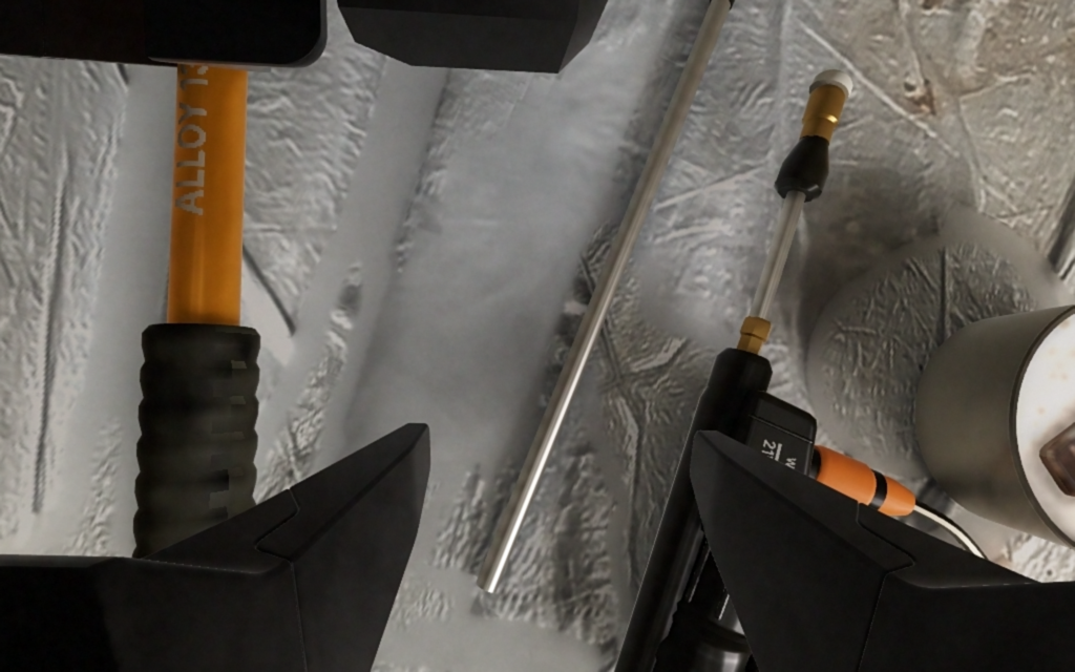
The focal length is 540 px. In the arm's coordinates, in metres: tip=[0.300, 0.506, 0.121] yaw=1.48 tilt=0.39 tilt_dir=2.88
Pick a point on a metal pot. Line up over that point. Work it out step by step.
Metal pot: at (996, 364)
Going straight down, the gripper lands at: (517, 402)
Gap right in the picture: about 0.228 m
Gap up in the picture: about 0.025 m
Picture right, in the arm's axes = (cos(yaw), sin(yaw)) = (cos(1.48), sin(1.48)) = (0.091, 0.996)
Picture up, in the arm's axes = (-sin(yaw), cos(yaw)) = (-0.996, 0.091)
Move = gap right * picture right + gap up * picture up = 0.228 * (0.091, 0.996) + 0.025 * (-0.996, 0.091) = (-0.004, 0.229) m
Target = tip + move = (0.300, 0.506) + (-0.004, 0.229) = (0.296, 0.735) m
Length of the move = sqrt((-0.004)^2 + 0.229^2) = 0.229 m
Lined up already (within 0.02 m)? 0.229 >= 0.02, so no
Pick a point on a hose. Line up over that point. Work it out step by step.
Hose: at (960, 536)
Going straight down, the gripper lands at: (517, 402)
Gap right in the picture: about 0.233 m
Gap up in the picture: about -0.064 m
Picture right, in the arm's axes = (cos(yaw), sin(yaw)) = (cos(1.48), sin(1.48)) = (0.091, 0.996)
Picture up, in the arm's axes = (-sin(yaw), cos(yaw)) = (-0.996, 0.091)
Move = gap right * picture right + gap up * picture up = 0.233 * (0.091, 0.996) + (-0.064) * (-0.996, 0.091) = (0.085, 0.226) m
Target = tip + move = (0.300, 0.506) + (0.085, 0.226) = (0.385, 0.732) m
Length of the move = sqrt(0.085^2 + 0.226^2) = 0.241 m
Lined up already (within 0.02 m)? 0.241 >= 0.02, so no
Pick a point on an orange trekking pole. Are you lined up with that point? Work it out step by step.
Orange trekking pole: at (175, 496)
Going straight down, the gripper lands at: (517, 402)
Gap right in the picture: about -0.087 m
Gap up in the picture: about -0.015 m
Picture right, in the arm's axes = (cos(yaw), sin(yaw)) = (cos(1.48), sin(1.48)) = (0.091, 0.996)
Picture up, in the arm's axes = (-sin(yaw), cos(yaw)) = (-0.996, 0.091)
Move = gap right * picture right + gap up * picture up = -0.087 * (0.091, 0.996) + (-0.015) * (-0.996, 0.091) = (0.007, -0.088) m
Target = tip + move = (0.300, 0.506) + (0.007, -0.088) = (0.307, 0.418) m
Length of the move = sqrt(0.007^2 + (-0.088)^2) = 0.088 m
Lined up (within 0.02 m)? 0.088 >= 0.02, so no
